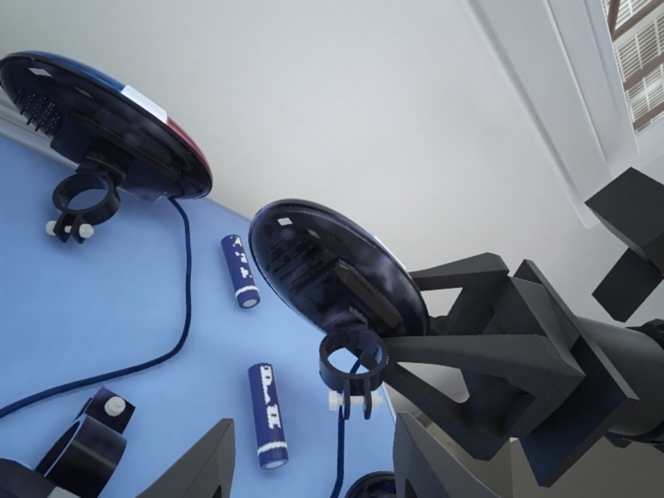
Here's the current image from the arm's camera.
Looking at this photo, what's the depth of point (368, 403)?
0.138 metres
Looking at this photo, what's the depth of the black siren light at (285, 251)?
0.168 metres
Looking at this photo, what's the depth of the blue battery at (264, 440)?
0.195 metres
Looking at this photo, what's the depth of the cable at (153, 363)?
0.183 metres
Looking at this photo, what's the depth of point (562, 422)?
0.191 metres
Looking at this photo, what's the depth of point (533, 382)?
0.172 metres
